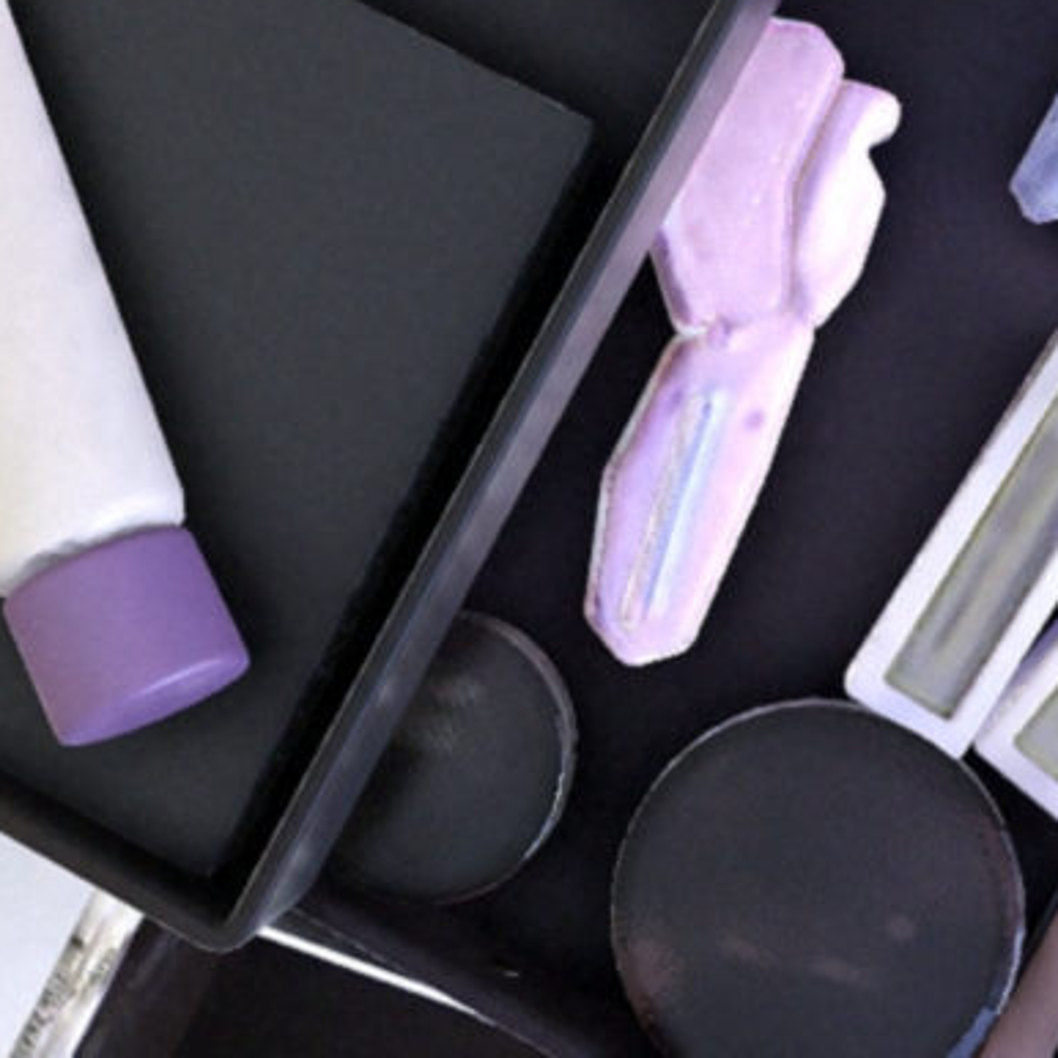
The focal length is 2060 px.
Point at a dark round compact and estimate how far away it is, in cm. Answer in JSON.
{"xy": [749, 856], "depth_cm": 30.2}
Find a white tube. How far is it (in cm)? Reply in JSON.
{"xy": [31, 346], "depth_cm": 26.5}
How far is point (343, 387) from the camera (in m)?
0.28
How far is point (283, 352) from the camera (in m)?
0.28
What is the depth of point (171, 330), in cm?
28.7
